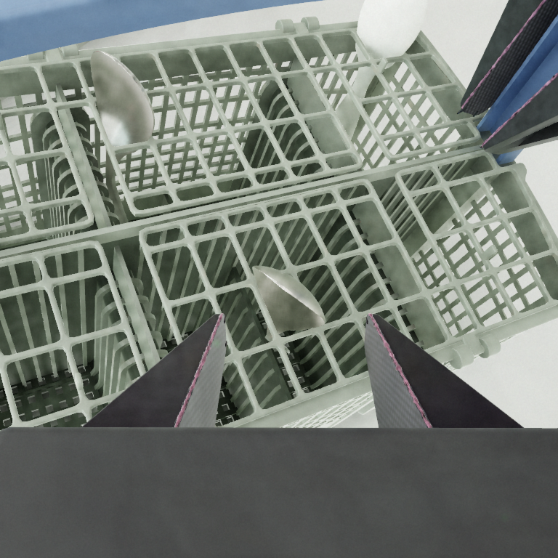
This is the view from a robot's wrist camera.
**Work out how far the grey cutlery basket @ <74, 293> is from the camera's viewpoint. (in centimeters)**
around 21.9 centimeters

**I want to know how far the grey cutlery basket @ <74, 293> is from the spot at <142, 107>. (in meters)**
around 0.069 meters

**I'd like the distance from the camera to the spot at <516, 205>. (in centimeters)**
around 25.2 centimeters

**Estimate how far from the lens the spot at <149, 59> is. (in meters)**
around 0.229 meters

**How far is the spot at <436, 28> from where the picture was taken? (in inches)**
around 18.6 inches

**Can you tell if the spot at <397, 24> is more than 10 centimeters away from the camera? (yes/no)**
yes

